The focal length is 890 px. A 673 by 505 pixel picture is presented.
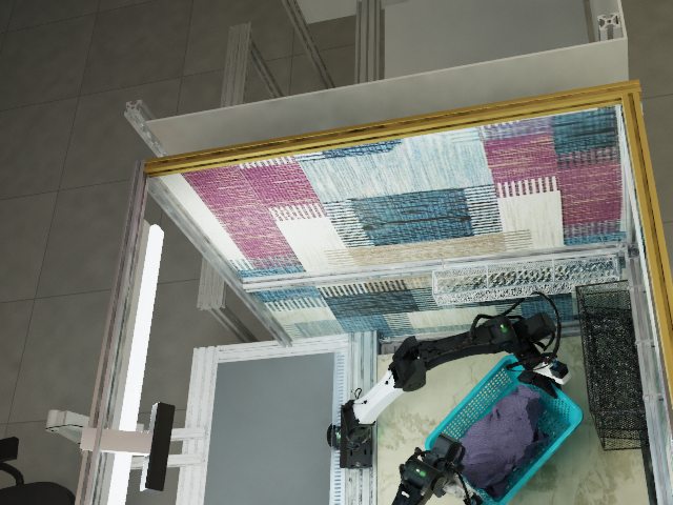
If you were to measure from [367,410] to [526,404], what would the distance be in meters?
0.408

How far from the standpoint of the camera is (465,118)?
1.723 meters

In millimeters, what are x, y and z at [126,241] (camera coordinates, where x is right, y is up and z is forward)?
(-436, 23, 1838)

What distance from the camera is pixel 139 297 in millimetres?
1832

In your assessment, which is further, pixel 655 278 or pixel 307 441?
pixel 307 441

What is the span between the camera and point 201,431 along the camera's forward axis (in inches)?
104.10

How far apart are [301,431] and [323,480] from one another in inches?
6.37

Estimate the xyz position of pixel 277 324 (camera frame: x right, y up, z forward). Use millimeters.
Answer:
(-176, -214, 2627)

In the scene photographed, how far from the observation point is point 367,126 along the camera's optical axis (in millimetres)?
1785

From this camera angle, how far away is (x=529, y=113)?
171.0cm

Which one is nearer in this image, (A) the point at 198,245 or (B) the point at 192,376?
(A) the point at 198,245

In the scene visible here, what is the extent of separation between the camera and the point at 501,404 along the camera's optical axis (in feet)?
7.747

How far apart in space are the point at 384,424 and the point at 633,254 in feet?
2.781

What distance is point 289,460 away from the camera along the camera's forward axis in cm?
253.7

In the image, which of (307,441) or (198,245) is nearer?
(198,245)

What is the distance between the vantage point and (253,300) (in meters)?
2.452

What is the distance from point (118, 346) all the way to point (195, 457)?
0.971m
